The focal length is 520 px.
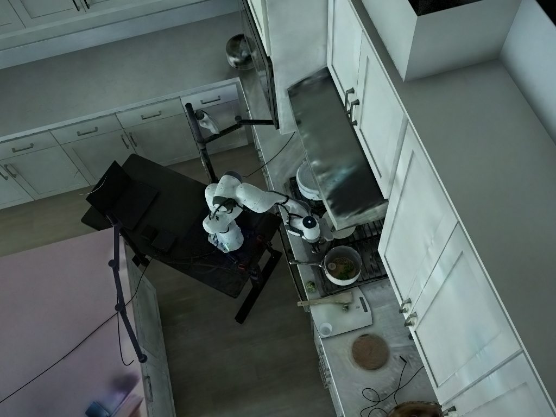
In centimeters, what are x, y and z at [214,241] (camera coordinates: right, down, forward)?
(-38.4, 20.3, 316.1)

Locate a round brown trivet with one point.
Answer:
(365, 355)

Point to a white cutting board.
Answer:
[364, 318]

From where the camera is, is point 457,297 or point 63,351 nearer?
point 457,297

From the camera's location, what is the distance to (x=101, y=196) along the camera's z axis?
3.345 meters

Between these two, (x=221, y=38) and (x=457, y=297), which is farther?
(x=221, y=38)

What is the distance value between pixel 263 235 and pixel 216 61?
53.79 inches

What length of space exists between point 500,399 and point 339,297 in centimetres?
140.4

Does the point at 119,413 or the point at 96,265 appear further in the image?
the point at 96,265

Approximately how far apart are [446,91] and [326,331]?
5.226 ft

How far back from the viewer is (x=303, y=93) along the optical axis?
242.9cm

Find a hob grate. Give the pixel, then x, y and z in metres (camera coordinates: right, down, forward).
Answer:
[324, 288], at (0.257, 0.439, 2.849)

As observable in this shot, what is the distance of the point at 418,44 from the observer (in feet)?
4.717

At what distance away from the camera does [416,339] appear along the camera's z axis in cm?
214.7

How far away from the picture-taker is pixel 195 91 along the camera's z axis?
3.674 meters

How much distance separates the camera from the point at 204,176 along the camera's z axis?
4411mm

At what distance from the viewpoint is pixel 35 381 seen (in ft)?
9.018

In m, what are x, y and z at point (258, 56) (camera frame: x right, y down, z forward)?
(-0.097, -0.762, 2.612)

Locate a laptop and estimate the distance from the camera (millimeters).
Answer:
(114, 179), 3407 millimeters

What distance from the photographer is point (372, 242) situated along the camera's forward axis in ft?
9.863

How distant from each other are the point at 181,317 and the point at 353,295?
1.538 metres

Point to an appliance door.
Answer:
(254, 52)
